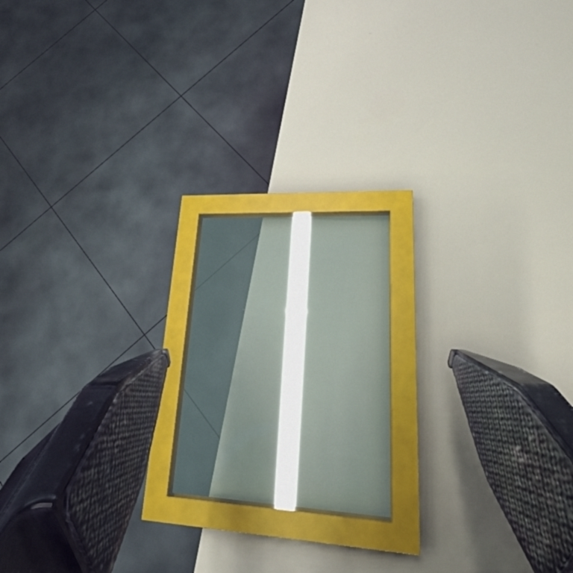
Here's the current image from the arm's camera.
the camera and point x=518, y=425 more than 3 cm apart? yes
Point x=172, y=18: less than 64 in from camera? yes
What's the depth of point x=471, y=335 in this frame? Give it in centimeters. about 14.7 cm
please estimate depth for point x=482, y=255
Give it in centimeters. about 15.3 cm
